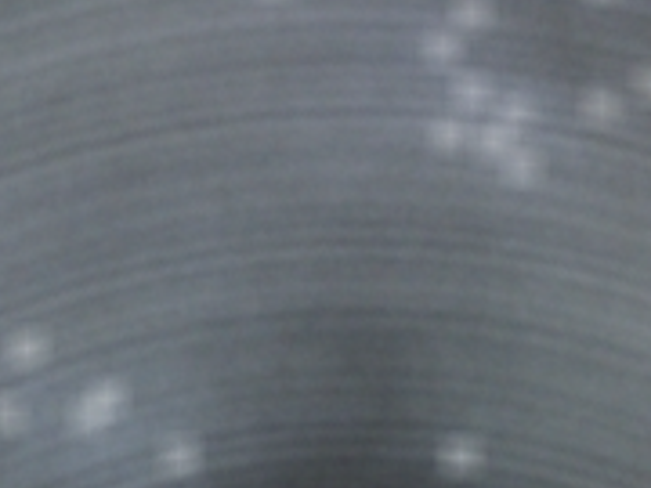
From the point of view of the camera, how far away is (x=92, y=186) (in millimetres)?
109

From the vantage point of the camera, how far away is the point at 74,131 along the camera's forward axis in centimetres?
11.0

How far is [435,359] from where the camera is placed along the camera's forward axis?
10.8 centimetres

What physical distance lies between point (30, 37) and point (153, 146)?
0.49 inches

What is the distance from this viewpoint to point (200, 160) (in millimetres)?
109

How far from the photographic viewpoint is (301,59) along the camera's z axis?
10.9cm

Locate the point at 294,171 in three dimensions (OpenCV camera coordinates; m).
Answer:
(-0.002, -0.005, 0.109)

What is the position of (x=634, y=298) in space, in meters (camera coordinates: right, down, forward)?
(0.023, 0.004, 0.108)

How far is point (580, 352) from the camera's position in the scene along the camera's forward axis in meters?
0.108

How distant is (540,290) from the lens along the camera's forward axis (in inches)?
4.25

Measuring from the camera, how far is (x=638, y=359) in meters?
0.108

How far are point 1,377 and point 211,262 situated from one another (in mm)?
18

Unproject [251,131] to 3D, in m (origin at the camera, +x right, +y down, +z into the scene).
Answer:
(-0.006, -0.008, 0.109)

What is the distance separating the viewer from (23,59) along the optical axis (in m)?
0.110
